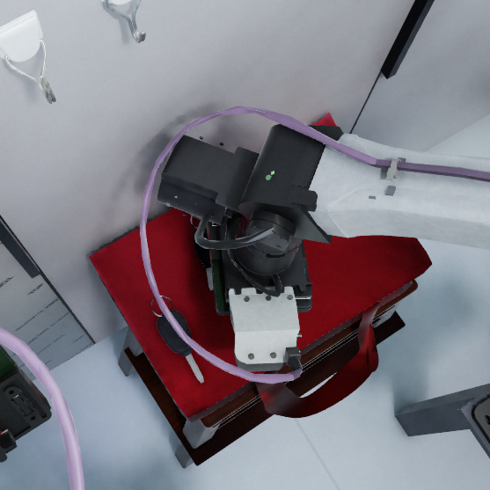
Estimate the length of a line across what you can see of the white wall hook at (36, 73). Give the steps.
Actual size ≈ 4.9 cm
Edge pixels: (11, 21), (51, 102)
Size in the image = sqrt((51 - 11)^2 + (102 - 21)^2) = 90 px
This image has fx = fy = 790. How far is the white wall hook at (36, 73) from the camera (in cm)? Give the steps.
Distance from the camera = focal length * actual size / size in the image = 790 * 4.9 / 90 = 43.0 cm
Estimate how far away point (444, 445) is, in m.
1.39
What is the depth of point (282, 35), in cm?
64.9
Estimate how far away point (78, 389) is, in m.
1.41
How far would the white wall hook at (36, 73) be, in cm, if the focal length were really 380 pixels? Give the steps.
Distance from the camera = focal length * actual size / size in the image = 380 * 4.9 / 90 = 20.7 cm
